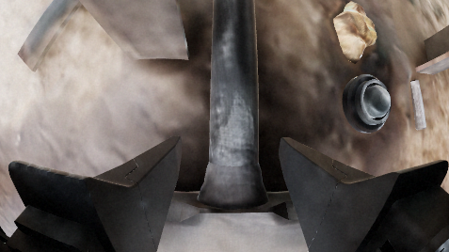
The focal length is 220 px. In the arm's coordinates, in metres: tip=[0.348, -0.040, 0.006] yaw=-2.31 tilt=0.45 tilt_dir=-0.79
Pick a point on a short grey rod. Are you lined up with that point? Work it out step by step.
Short grey rod: at (419, 121)
Where the gripper would land: (228, 144)
Offset right in the picture ≈ 0.166 m
Offset up in the picture ≈ 0.011 m
Picture right, in the arm's axes = (cos(yaw), sin(yaw)) = (cos(-2.31), sin(-2.31)) = (-0.674, -0.739)
Picture up, in the arm's axes = (-sin(yaw), cos(yaw)) = (0.739, -0.674)
Move = offset right × picture right + offset up × picture up = 0.166 × (-0.674, -0.739) + 0.011 × (0.739, -0.674) = (-0.104, -0.130) m
Target = tip + move = (0.348, -0.040) + (-0.104, -0.130) = (0.244, -0.170) m
Length of the move = √((-0.104)² + (-0.130)²) = 0.166 m
Lined up (within 0.02 m)? 0.166 ≥ 0.02, so no
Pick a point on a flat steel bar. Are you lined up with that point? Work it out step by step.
Flat steel bar: at (56, 19)
Where the gripper would land: (228, 144)
Offset right in the picture ≈ -0.142 m
Offset up in the picture ≈ 0.090 m
Picture right, in the arm's axes = (cos(yaw), sin(yaw)) = (cos(-2.31), sin(-2.31)) = (-0.674, -0.739)
Picture up, in the arm's axes = (-sin(yaw), cos(yaw)) = (0.739, -0.674)
Move = offset right × picture right + offset up × picture up = -0.142 × (-0.674, -0.739) + 0.090 × (0.739, -0.674) = (0.162, 0.044) m
Target = tip + move = (0.348, -0.040) + (0.162, 0.044) = (0.510, 0.004) m
Length of the move = √(0.162² + 0.044²) = 0.168 m
Lined up (within 0.02 m)? 0.168 ≥ 0.02, so no
